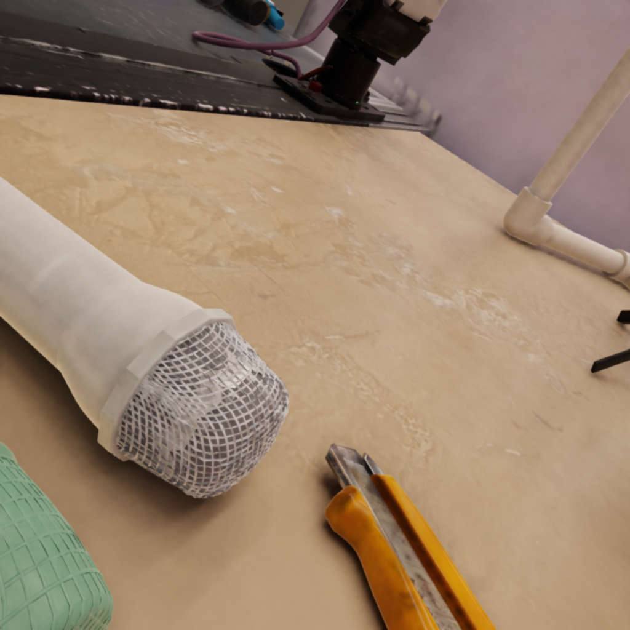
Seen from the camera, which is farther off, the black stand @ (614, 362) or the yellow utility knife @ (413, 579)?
The black stand.
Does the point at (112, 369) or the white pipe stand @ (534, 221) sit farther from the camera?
The white pipe stand @ (534, 221).
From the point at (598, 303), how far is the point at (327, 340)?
42.4 cm.
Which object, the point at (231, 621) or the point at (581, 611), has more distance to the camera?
The point at (581, 611).
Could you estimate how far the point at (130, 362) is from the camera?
16.4 cm.
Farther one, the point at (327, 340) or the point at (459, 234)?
The point at (459, 234).
